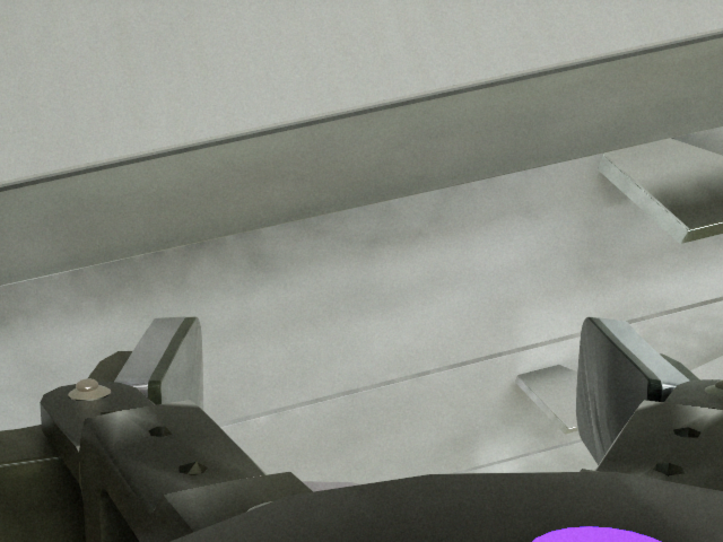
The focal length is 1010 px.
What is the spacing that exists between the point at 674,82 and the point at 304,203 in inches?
3.43

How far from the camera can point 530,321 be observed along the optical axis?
397mm

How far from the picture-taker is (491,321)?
0.39 metres

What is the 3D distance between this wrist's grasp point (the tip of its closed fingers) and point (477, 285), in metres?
0.18

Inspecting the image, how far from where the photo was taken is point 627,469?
0.09m

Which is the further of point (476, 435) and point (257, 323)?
point (476, 435)

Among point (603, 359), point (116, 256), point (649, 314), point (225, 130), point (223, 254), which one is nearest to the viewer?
point (603, 359)

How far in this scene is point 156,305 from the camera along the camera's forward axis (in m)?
0.30

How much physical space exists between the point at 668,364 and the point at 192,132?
105 mm

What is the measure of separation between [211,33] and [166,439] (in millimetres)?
135

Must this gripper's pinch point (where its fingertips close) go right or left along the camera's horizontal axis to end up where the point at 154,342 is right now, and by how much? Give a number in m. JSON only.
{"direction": "left", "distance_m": 0.036}

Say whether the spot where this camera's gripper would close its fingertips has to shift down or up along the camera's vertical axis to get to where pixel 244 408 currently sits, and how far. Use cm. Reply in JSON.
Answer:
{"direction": "down", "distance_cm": 4.0}

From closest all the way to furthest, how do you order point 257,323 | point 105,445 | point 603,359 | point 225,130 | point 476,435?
point 105,445 < point 603,359 < point 225,130 < point 257,323 < point 476,435

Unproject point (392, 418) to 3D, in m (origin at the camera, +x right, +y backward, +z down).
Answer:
(0.014, -0.461, 0.068)

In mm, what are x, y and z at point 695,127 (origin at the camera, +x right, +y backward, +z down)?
(81, -245, -35)

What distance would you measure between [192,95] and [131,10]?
27 millimetres

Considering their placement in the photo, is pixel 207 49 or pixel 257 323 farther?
pixel 257 323

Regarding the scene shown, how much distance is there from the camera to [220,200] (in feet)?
0.72

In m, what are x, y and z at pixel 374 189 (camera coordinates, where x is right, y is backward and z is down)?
(0.003, -0.233, -0.019)

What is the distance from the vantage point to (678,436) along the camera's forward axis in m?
0.10

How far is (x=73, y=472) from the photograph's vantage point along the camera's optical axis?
110 mm

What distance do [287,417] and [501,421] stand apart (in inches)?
5.60

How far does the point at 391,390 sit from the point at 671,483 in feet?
1.26

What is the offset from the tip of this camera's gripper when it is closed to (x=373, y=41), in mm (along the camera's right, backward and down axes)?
(-2, -34, -63)

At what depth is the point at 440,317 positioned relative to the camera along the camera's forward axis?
0.37m

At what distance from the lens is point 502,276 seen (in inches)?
13.71

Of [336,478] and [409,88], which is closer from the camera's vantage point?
[409,88]
